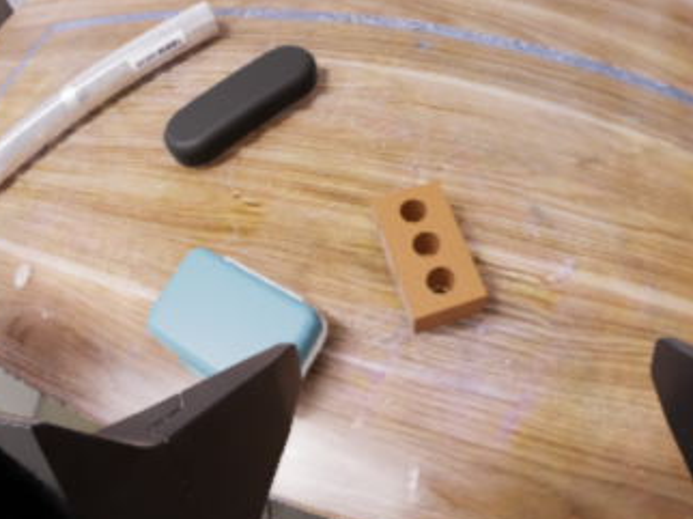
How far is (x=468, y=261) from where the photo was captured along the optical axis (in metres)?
0.316

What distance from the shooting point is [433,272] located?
1.057ft

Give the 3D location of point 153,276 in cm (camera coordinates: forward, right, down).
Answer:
(38.9, -16.5, 1.0)

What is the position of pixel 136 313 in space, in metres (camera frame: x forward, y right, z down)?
(0.377, -0.178, 0.039)

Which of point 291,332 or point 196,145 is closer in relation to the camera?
point 291,332

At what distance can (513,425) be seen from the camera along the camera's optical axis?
0.295 meters

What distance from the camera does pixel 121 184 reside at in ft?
1.450

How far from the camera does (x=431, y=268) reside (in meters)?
0.317

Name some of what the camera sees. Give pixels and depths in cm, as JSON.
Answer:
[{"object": "black glasses case", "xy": [186, 141], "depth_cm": 40.4}, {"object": "brown brick", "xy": [401, 227], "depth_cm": 33.4}]

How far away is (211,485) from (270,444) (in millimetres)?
22

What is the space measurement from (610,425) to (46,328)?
48.1 centimetres

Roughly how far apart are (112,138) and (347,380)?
367 mm

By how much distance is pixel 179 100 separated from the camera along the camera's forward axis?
48.1 centimetres

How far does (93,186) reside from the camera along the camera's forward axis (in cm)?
44.9

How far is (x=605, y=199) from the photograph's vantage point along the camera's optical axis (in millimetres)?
362

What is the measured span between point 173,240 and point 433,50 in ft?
1.025

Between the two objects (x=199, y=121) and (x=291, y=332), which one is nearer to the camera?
(x=291, y=332)

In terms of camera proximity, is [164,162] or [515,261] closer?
[515,261]
